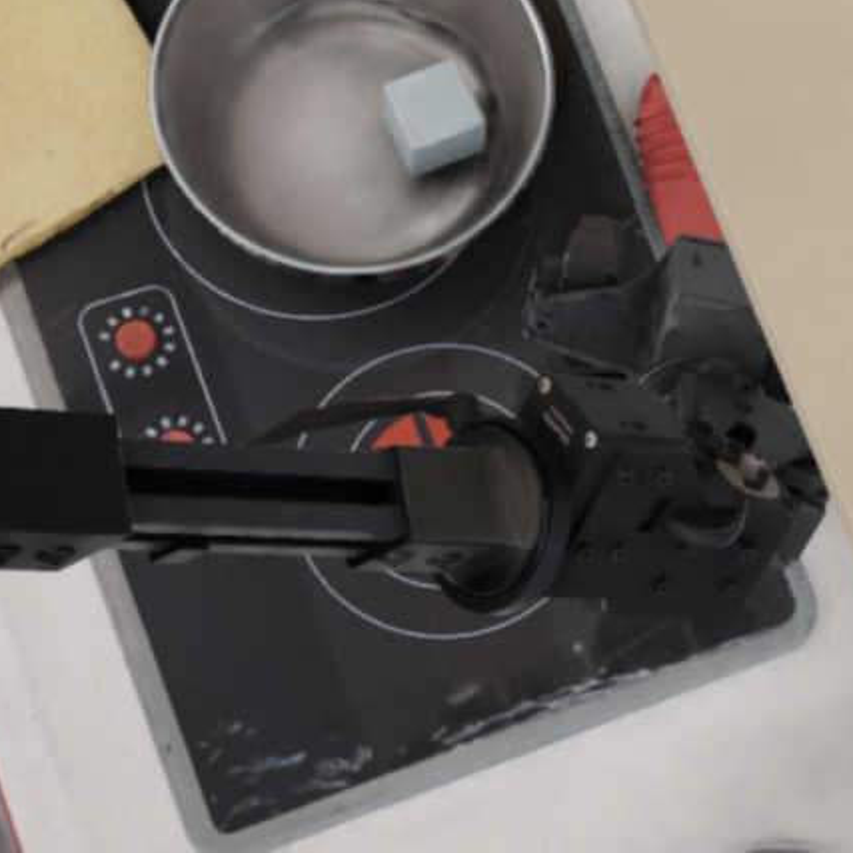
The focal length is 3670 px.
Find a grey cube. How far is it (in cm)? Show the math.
Location: (426, 118)
Endpoints: (391, 133), (476, 99)
Size in the image = √((476 − 391)² + (133 − 99)²) = 92 px
True size ≈ 2.9 cm
Distance from the camera = focal length × true size / size in the image = 3670 × 2.9 / 92 = 115.7 cm
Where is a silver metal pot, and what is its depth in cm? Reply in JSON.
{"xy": [226, 66], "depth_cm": 113.0}
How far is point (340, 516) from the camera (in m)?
0.848
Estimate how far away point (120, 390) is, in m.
1.095
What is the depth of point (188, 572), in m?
1.080
